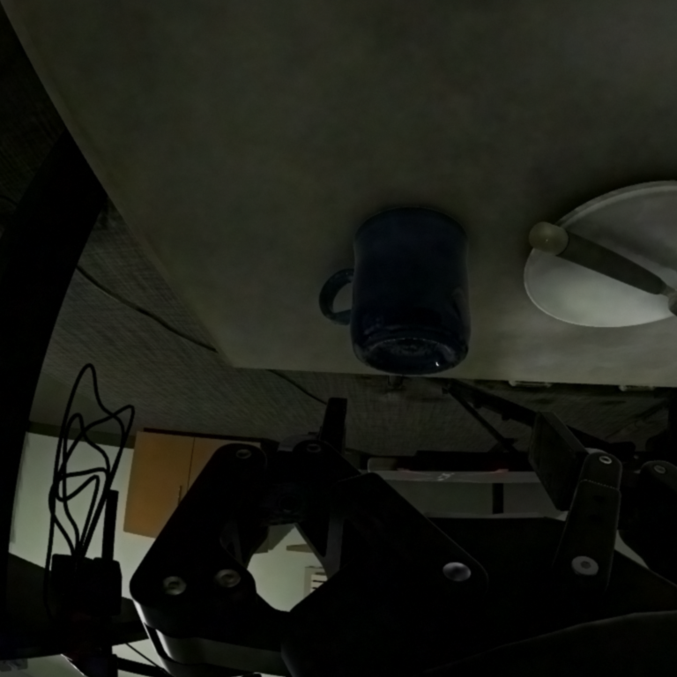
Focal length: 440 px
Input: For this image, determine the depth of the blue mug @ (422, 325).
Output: 7.1 in
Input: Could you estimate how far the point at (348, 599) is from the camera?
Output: 2.7 in
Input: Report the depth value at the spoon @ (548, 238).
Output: 6.9 in
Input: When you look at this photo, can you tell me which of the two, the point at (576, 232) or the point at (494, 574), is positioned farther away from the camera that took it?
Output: the point at (576, 232)
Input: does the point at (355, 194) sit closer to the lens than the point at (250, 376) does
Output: yes
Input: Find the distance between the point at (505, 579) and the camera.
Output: 2.8 in
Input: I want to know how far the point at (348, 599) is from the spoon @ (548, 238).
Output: 6.6 in
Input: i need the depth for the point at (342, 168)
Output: 7.4 in
